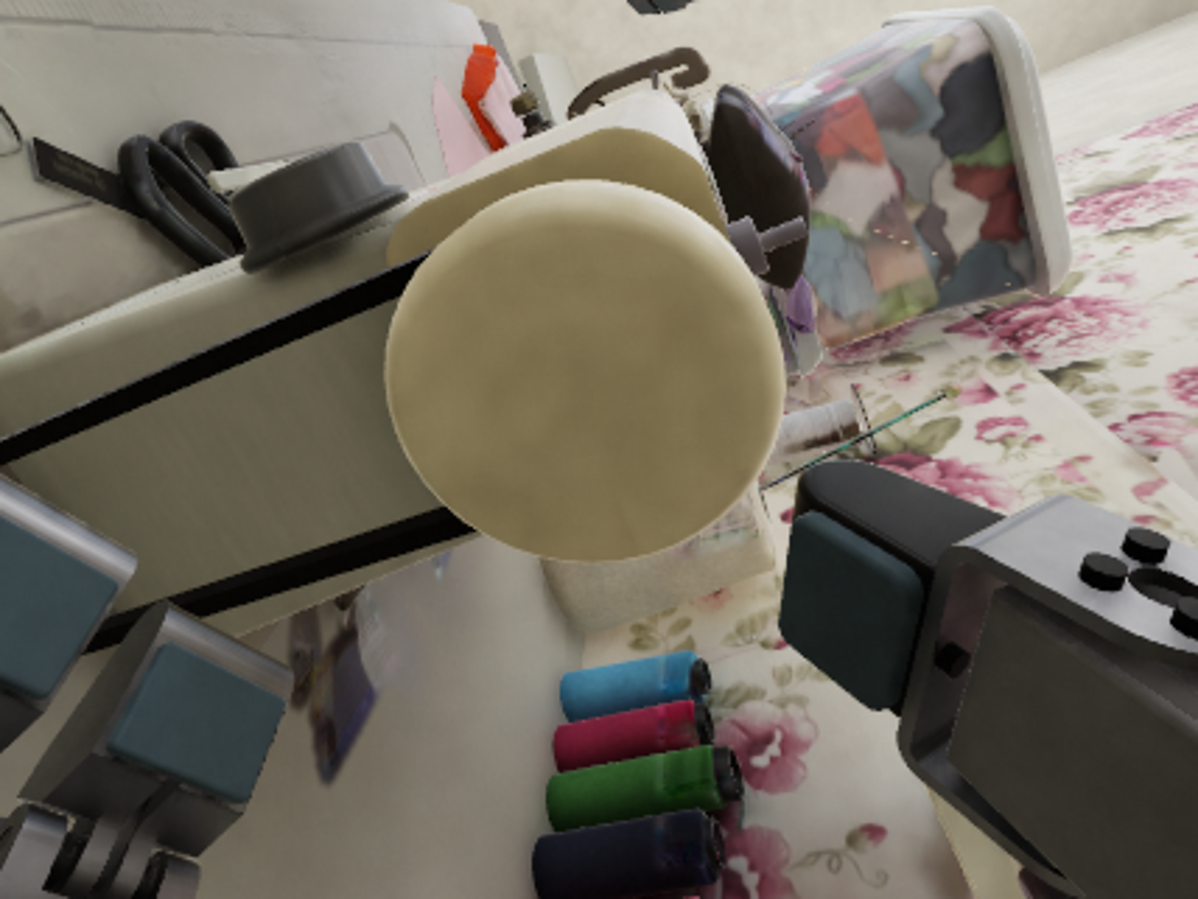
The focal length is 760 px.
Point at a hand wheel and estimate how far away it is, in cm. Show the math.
Pixel: (513, 354)
Opposite edges: (448, 235), (727, 514)
Apparent size = sqrt((727 - 448)^2 + (514 - 235)^2) = 395 px
Real size: about 7.4 cm
Distance = focal length * real size / apparent size = 760 * 7.4 / 395 = 14.2 cm
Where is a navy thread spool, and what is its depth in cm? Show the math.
Pixel: (687, 838)
Opposite edges: (532, 875), (724, 843)
Apparent size = sqrt((724 - 532)^2 + (875 - 843)^2) = 195 px
Real size: about 11.2 cm
Distance = focal length * real size / apparent size = 760 * 11.2 / 195 = 43.7 cm
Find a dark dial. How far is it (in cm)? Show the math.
Pixel: (270, 217)
Opposite edges: (241, 233), (377, 168)
Apparent size = sqrt((377 - 241)^2 + (233 - 168)^2) = 151 px
Real size: about 3.9 cm
Distance = focal length * real size / apparent size = 760 * 3.9 / 151 = 19.6 cm
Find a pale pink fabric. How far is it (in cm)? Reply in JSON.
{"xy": [466, 141], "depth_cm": 81.1}
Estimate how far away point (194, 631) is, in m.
0.119
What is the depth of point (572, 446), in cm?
14.9
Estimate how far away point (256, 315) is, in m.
0.202
